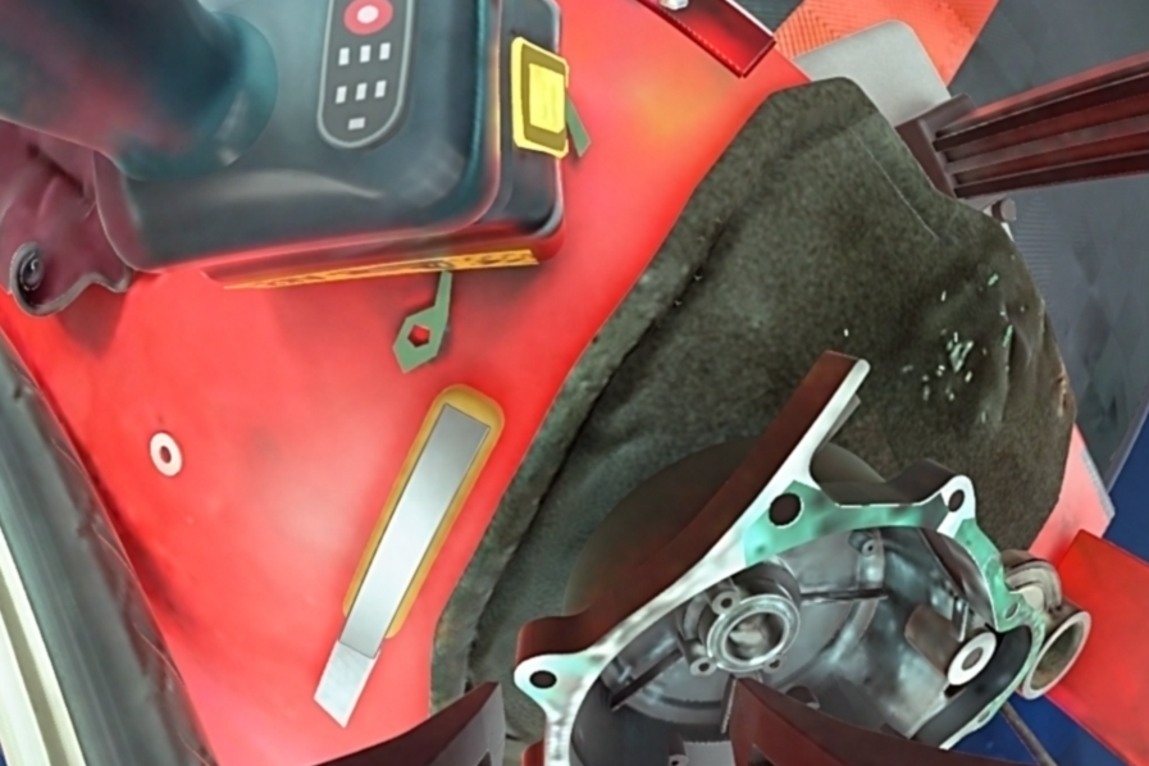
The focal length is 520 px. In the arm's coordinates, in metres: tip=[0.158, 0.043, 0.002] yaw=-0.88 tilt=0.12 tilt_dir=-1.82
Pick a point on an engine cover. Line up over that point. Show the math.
Engine cover: pixel (756, 584)
Spot straight below the gripper: (609, 646)
Offset right in the picture: about 0.058 m
Offset up in the picture: about -0.024 m, ignoring height (the point only appears above the landing spot because of the viewpoint)
Picture right, in the arm's axes = (cos(yaw), sin(yaw)) = (cos(-0.88), sin(-0.88)) = (0.637, -0.771)
Picture up, in the arm's axes = (-sin(yaw), cos(yaw)) = (0.771, 0.637)
Move = offset right * picture right + offset up * picture up = 0.058 * (0.637, -0.771) + (-0.024) * (0.771, 0.637) = (0.018, -0.060) m
Goal = tip + move = (0.158, 0.043) + (0.018, -0.060) = (0.176, -0.017) m
Distance to move = sqrt(0.018^2 + (-0.060)^2) = 0.063 m
Lined up before moving (within 0.02 m)? 0.063 >= 0.02, so no
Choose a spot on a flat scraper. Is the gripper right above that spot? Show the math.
Flat scraper: pixel (436, 486)
Spot straight below the gripper: (609, 646)
Offset right in the picture: about -0.051 m
Offset up in the picture: about 0.016 m
Picture right, in the arm's axes = (cos(yaw), sin(yaw)) = (cos(-0.88), sin(-0.88)) = (0.637, -0.771)
Picture up, in the arm's axes = (-sin(yaw), cos(yaw)) = (0.771, 0.637)
Move = offset right * picture right + offset up * picture up = -0.051 * (0.637, -0.771) + 0.016 * (0.771, 0.637) = (-0.020, 0.050) m
Goal = tip + move = (0.158, 0.043) + (-0.020, 0.050) = (0.138, 0.093) m
Distance to move = sqrt((-0.020)^2 + 0.050^2) = 0.054 m
Lined up (within 0.02 m)? 0.054 >= 0.02, so no
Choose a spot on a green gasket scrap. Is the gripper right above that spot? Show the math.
Green gasket scrap: pixel (411, 360)
Spot straight below the gripper: (609, 646)
Offset right in the picture: about -0.059 m
Offset up in the picture: about 0.055 m
Picture right, in the arm's axes = (cos(yaw), sin(yaw)) = (cos(-0.88), sin(-0.88)) = (0.637, -0.771)
Picture up, in the arm's axes = (-sin(yaw), cos(yaw)) = (0.771, 0.637)
Move = offset right * picture right + offset up * picture up = -0.059 * (0.637, -0.771) + 0.055 * (0.771, 0.637) = (0.005, 0.081) m
Goal = tip + move = (0.158, 0.043) + (0.005, 0.081) = (0.163, 0.124) m
Distance to move = sqrt(0.005^2 + 0.081^2) = 0.081 m
Lined up (within 0.02 m)? 0.081 >= 0.02, so no
